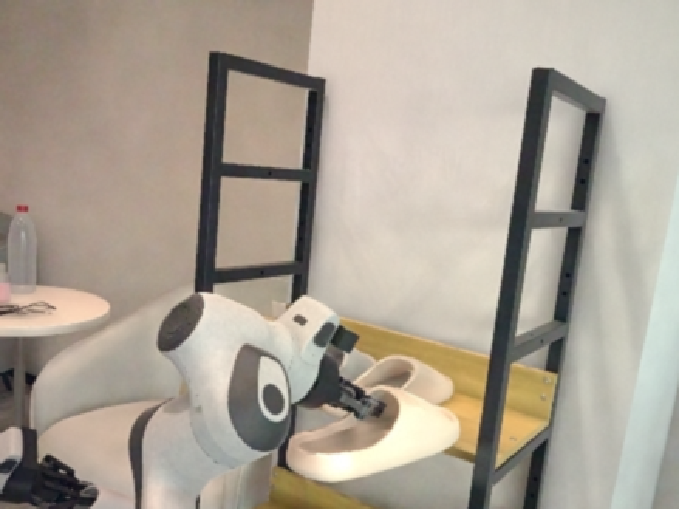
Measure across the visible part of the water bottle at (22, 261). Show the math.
Physical span ~ 31.1 cm
Opposite edges: (22, 206), (22, 293)
Apparent span = 293 - 206 = 87 px
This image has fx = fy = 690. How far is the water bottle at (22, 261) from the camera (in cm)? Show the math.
Depth = focal length * physical span / apparent span = 690 * 31.1 / 87 = 246.7 cm
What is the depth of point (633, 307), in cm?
113.0
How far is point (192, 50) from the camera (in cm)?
245.0
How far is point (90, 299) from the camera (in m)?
2.53
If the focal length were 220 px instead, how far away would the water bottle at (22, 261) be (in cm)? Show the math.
Depth = focal length * physical span / apparent span = 220 * 31.1 / 87 = 78.6 cm
